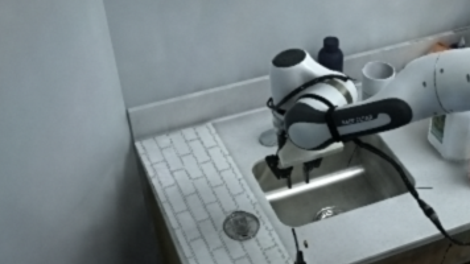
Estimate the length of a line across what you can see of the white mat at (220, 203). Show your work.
Real size: about 22.0 cm
Opposite edges: (171, 225), (250, 190)
Size in the image = sqrt((250 - 171)^2 + (225 - 190)^2) = 86 px
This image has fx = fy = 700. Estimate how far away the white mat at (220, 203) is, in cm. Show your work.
Distance = focal length * real size / size in the image = 700 * 22.0 / 86 = 179.1 cm
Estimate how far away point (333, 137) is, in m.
1.290
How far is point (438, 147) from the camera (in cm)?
188.1
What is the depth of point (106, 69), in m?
1.722
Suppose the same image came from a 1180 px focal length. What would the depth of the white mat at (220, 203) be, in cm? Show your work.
Distance = focal length * real size / size in the image = 1180 * 22.0 / 86 = 301.9 cm
